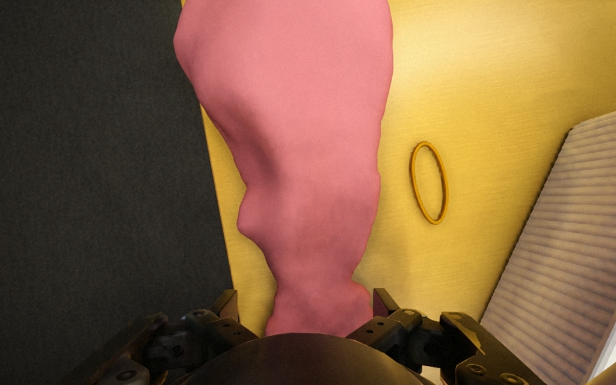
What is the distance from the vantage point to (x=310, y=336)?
6.7cm

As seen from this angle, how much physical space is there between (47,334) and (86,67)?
34.12 inches

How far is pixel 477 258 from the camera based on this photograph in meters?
0.242

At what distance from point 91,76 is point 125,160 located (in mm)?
290

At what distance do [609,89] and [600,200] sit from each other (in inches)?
4.68

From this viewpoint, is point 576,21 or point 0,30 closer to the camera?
point 576,21

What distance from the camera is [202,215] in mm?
985

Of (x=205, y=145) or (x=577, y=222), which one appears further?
(x=205, y=145)

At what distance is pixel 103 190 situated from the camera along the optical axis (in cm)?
99.1

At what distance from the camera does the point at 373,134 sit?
0.205m

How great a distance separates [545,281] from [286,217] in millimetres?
167

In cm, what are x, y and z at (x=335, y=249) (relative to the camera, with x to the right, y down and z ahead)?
(1.9, 3.9, 21.5)

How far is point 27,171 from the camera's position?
0.995 m

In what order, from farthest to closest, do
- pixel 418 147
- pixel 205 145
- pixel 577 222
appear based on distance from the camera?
pixel 205 145 > pixel 418 147 > pixel 577 222

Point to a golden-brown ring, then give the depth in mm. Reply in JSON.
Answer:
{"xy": [411, 162], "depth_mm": 238}

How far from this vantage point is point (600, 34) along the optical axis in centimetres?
24.0

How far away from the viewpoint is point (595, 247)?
17.2 centimetres

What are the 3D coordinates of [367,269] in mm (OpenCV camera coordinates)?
(47, 60, 243)
